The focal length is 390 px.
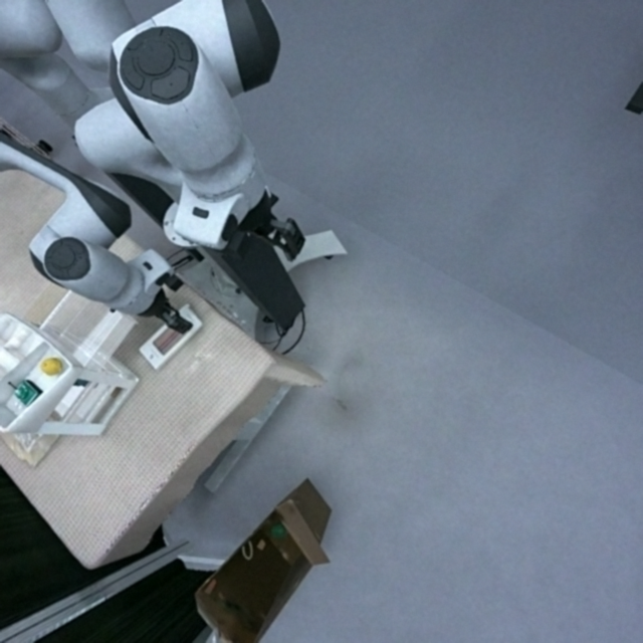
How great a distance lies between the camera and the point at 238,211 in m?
0.458

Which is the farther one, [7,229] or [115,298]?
[7,229]

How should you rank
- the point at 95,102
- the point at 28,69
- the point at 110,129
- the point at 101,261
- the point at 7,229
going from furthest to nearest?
1. the point at 7,229
2. the point at 95,102
3. the point at 28,69
4. the point at 110,129
5. the point at 101,261

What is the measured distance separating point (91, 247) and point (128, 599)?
3.218ft

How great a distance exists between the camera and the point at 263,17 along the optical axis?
0.397m

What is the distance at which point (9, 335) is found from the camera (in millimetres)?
799

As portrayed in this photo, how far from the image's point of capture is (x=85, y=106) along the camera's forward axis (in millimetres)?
1031

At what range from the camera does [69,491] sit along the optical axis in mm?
879

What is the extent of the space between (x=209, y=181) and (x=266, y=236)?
0.151 metres

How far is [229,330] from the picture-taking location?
3.075 ft

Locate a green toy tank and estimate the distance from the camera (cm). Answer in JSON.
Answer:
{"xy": [28, 396], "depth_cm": 72.9}

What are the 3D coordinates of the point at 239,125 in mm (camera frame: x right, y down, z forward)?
(-83, -198, 396)

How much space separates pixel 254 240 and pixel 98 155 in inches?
17.81

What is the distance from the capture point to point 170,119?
33.9 cm

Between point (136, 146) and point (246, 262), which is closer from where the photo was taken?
point (136, 146)

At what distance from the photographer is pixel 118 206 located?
674mm

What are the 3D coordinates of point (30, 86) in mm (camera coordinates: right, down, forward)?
(-699, -564, 944)

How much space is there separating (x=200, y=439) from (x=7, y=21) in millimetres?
938
